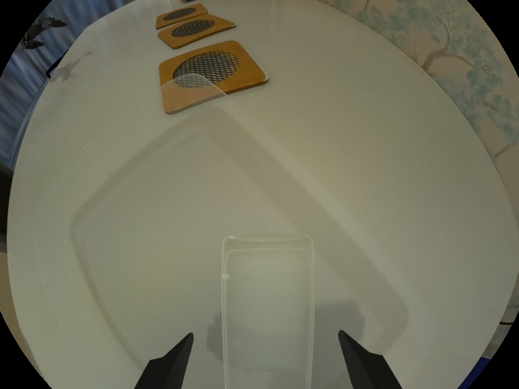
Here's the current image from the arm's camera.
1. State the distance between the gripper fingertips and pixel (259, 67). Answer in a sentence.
Right now, pixel (259, 67) is 29.7 centimetres from the gripper tips.
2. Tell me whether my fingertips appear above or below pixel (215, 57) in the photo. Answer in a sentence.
The fingertips appear below pixel (215, 57) in the photo.
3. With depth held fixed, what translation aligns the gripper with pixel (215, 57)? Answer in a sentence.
Pointing the fingers straight at pixel (215, 57) calls for a shift of 7.3 centimetres to the left and 28.8 centimetres up.
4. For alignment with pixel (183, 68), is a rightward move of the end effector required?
No
